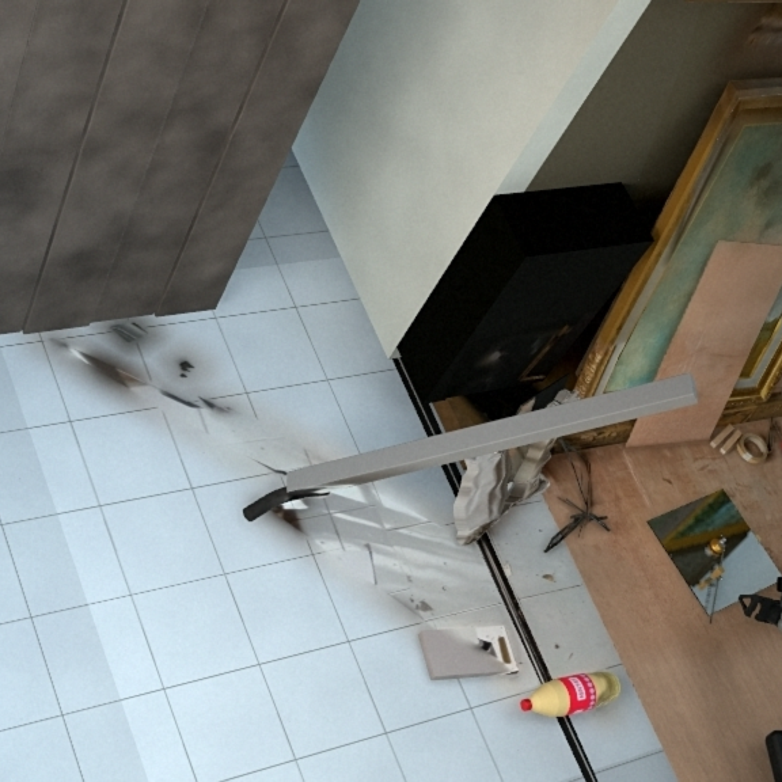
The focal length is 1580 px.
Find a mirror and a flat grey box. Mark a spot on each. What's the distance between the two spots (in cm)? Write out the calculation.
Mirror: at (748, 557), depth ≈ 494.1 cm
Flat grey box: at (492, 650), depth ≈ 438.7 cm
Offset across the image ≈ 86.7 cm
Depth offset = 494.1 − 438.7 = 55.4 cm
Distance = √(offset across the image² + depth offset²) = √(86.7² + 55.4²) = 102.9 cm
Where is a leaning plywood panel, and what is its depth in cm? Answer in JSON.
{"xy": [743, 302], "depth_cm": 481.1}
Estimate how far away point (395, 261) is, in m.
4.745
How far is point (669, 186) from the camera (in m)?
4.608
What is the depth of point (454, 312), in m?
4.507
